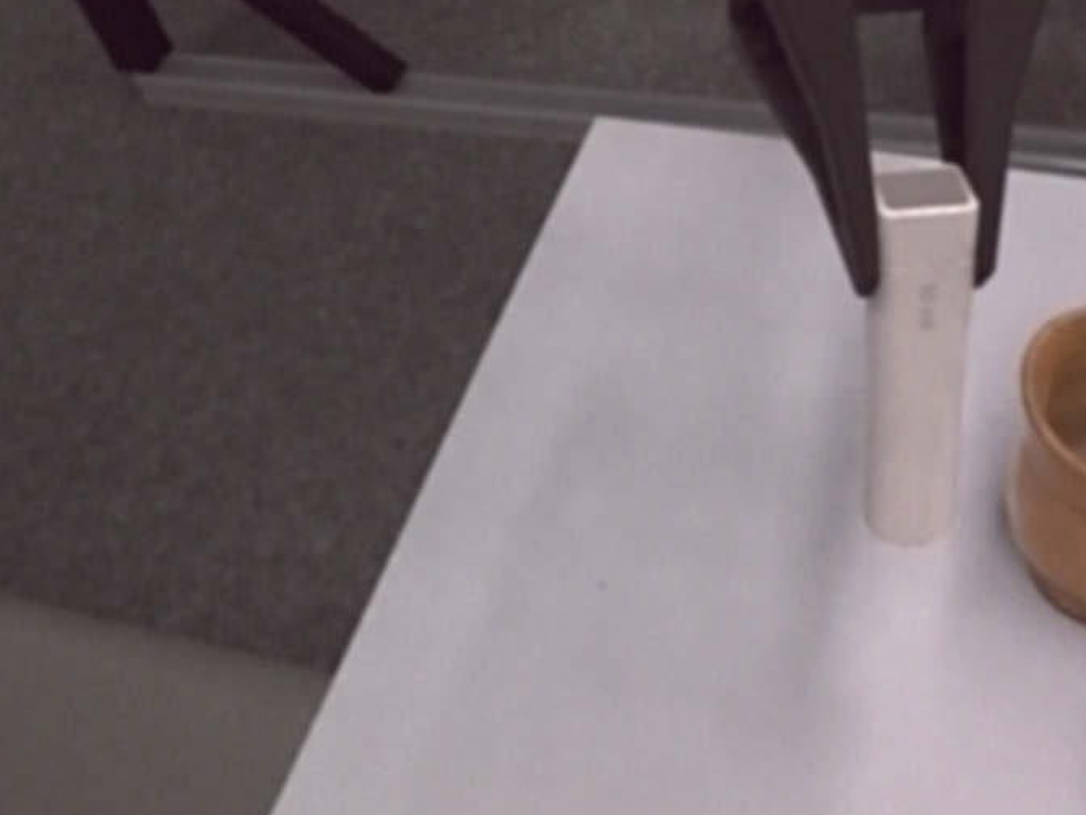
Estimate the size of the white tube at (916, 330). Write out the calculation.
Actual span ≈ 6.4 cm
Edge pixels: (909, 460), (927, 165)
Span in the image = √((927 − 909)² + (460 − 165)²) = 296 px
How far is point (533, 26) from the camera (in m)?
1.61
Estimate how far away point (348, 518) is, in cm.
116.6
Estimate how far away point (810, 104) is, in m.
0.26
